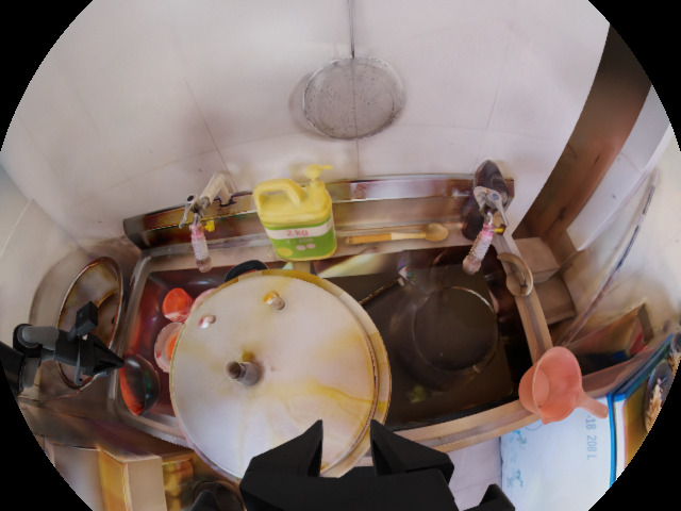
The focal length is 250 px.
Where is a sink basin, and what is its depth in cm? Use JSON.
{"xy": [511, 313], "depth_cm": 50.8}
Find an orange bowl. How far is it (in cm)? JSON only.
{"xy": [180, 299], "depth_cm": 71.2}
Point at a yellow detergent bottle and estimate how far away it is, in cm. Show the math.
Location: (310, 230)
Edges: (262, 224), (332, 213)
Size in the image = sqrt((332 - 262)^2 + (224 - 213)^2) = 71 px
True size ≈ 14.5 cm
Distance = focal length * true size / size in the image = 250 * 14.5 / 71 = 51.1 cm
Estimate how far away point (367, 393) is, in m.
0.237
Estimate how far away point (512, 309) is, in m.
0.503
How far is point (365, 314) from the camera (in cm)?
30.4
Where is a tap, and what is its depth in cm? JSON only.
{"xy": [201, 250], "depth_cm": 45.4}
